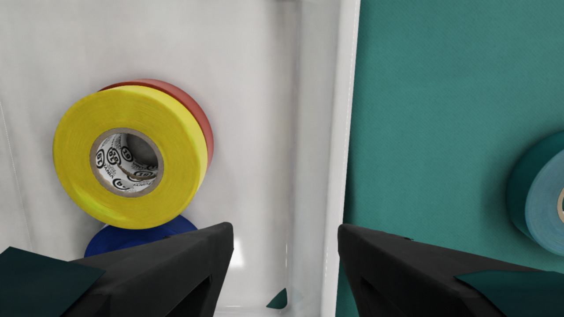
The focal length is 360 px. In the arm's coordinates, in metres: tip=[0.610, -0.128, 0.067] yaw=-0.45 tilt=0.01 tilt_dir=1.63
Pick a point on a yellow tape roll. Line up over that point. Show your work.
Yellow tape roll: pixel (87, 138)
Going straight down, the gripper lands at: (284, 156)
Offset right in the picture ≈ -0.098 m
Offset up in the picture ≈ 0.021 m
Picture right, in the arm's axes = (cos(yaw), sin(yaw)) = (cos(-0.45), sin(-0.45)) = (0.900, -0.435)
Picture up, in the arm's axes = (-sin(yaw), cos(yaw)) = (0.435, 0.900)
Move = offset right × picture right + offset up × picture up = -0.098 × (0.900, -0.435) + 0.021 × (0.435, 0.900) = (-0.079, 0.062) m
Target = tip + move = (0.610, -0.128) + (-0.079, 0.062) = (0.531, -0.066) m
Length of the move = √((-0.079)² + 0.062²) = 0.100 m
Lined up before the move (within 0.02 m)? 0.100 ≥ 0.02, so no
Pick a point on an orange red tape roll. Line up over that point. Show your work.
Orange red tape roll: pixel (152, 84)
Going straight down, the gripper lands at: (284, 156)
Offset right in the picture ≈ -0.070 m
Offset up in the picture ≈ 0.045 m
Picture right, in the arm's axes = (cos(yaw), sin(yaw)) = (cos(-0.45), sin(-0.45)) = (0.900, -0.435)
Picture up, in the arm's axes = (-sin(yaw), cos(yaw)) = (0.435, 0.900)
Move = offset right × picture right + offset up × picture up = -0.070 × (0.900, -0.435) + 0.045 × (0.435, 0.900) = (-0.043, 0.071) m
Target = tip + move = (0.610, -0.128) + (-0.043, 0.071) = (0.567, -0.057) m
Length of the move = √((-0.043)² + 0.071²) = 0.083 m
Lined up before the move (within 0.02 m)? 0.083 ≥ 0.02, so no
